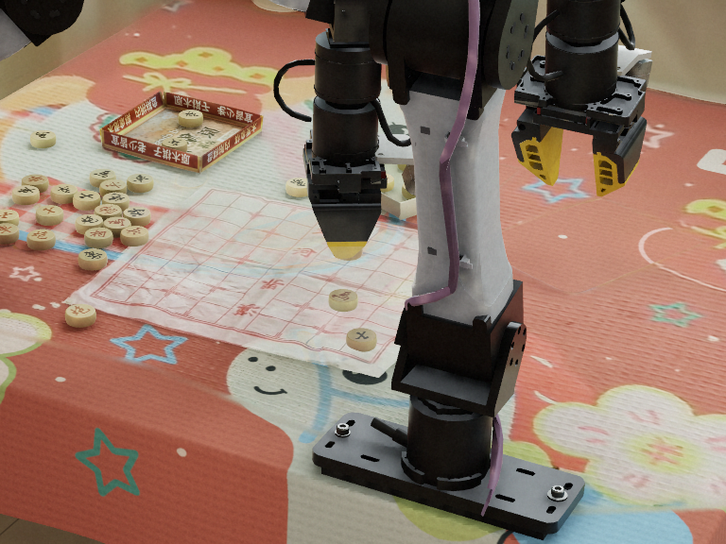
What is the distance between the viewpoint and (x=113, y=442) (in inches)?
60.06

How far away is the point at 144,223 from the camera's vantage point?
181.9 cm

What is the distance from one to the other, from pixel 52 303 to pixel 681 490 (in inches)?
22.70

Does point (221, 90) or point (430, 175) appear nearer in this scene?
point (430, 175)

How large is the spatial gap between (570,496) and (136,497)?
356mm

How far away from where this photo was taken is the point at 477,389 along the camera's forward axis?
1402 millimetres

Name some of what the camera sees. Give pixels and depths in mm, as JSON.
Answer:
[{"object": "red brown printed box", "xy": [205, 142], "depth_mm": 1999}, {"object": "black chariot", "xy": [146, 182], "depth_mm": 1884}]

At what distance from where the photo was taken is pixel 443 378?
1.42m

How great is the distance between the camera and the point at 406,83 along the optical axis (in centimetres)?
124.9

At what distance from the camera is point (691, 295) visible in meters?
1.74

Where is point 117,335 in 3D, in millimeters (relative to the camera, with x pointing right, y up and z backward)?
(-209, -54, -1635)

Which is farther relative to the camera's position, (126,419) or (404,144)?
(404,144)

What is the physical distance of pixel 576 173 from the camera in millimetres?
1965

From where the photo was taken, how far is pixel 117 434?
1520 mm

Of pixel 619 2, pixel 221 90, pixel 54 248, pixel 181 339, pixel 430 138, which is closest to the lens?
pixel 430 138

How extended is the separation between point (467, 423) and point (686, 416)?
245 millimetres

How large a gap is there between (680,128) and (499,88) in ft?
2.91

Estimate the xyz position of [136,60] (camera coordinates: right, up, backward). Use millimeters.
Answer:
(-259, 242, -2199)
